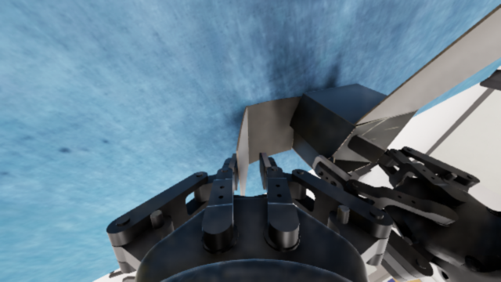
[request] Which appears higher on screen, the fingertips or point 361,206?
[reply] The fingertips.
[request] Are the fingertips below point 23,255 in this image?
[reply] No.
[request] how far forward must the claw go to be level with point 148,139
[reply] 2.1 cm.
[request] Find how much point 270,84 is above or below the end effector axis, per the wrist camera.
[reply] 8.2 cm up.
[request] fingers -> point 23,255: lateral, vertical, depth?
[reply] 31.2 cm to the left, 14.2 cm down, 1.3 cm forward.
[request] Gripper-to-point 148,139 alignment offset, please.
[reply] 11.5 cm to the left, 2.1 cm up.
